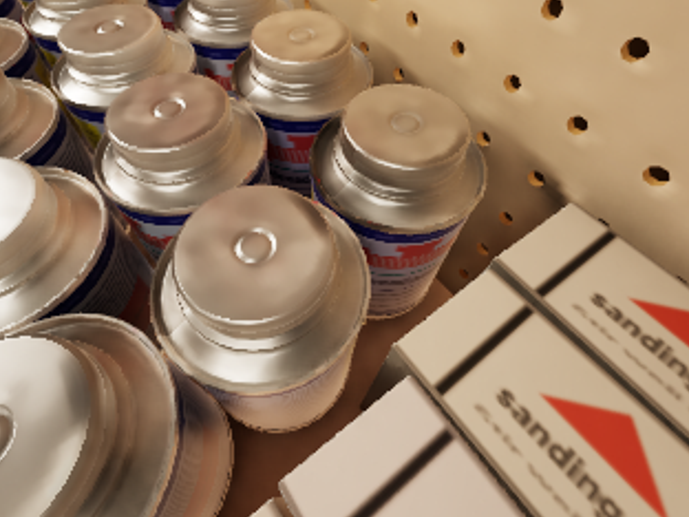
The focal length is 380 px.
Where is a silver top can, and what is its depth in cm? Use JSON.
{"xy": [290, 336], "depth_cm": 10.0}
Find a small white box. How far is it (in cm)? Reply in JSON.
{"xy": [489, 361], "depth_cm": 9.4}
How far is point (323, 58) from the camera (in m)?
0.153
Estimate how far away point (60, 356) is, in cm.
8.5
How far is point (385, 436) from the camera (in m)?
0.085
